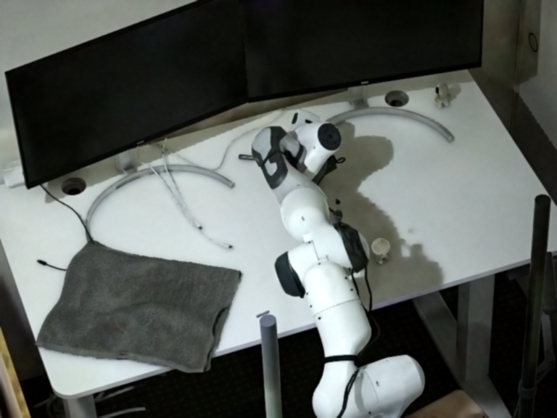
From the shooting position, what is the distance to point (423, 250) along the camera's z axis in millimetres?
4536

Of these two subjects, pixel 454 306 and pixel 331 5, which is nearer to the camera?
pixel 331 5

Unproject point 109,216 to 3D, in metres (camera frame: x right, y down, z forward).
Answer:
(-0.430, 0.019, 4.650)

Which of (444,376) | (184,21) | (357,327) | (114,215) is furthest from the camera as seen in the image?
(444,376)

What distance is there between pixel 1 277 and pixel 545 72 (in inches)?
62.55

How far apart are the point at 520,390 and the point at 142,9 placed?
1.335m

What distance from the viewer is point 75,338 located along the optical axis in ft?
14.264

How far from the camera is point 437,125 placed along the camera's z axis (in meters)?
4.809

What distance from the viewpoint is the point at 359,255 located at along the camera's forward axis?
160.96 inches

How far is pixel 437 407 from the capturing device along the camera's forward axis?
14.564 feet

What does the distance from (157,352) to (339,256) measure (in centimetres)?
53.5

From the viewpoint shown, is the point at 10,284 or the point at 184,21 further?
the point at 10,284

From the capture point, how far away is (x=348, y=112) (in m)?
4.851

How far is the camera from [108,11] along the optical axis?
14.773 feet

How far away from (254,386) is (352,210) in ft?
3.227

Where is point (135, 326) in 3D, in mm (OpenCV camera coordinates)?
(-342, 282, 4376)

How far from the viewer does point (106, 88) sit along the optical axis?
4.380 metres
